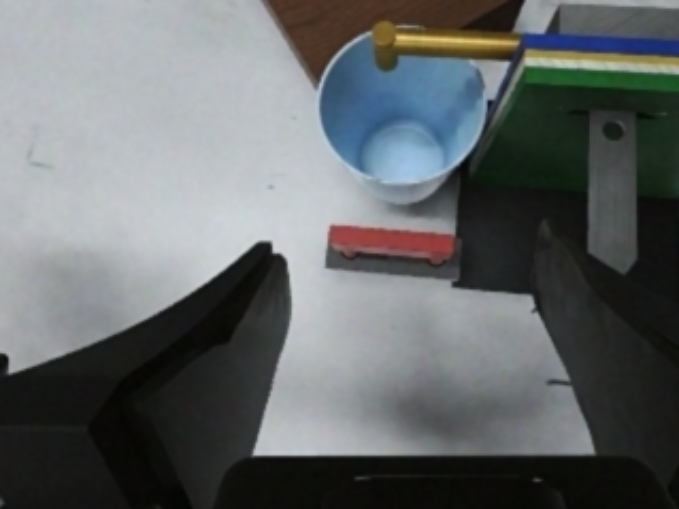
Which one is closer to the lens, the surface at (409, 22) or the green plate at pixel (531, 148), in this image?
green plate at pixel (531, 148)
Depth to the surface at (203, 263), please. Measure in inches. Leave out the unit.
10.7
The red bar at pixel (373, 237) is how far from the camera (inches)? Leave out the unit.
7.5
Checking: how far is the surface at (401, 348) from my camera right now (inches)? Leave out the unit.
9.6
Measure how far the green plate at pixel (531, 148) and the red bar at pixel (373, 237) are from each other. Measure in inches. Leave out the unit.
3.2
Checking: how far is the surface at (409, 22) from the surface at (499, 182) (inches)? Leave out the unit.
4.1
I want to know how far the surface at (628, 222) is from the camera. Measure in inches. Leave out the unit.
5.0
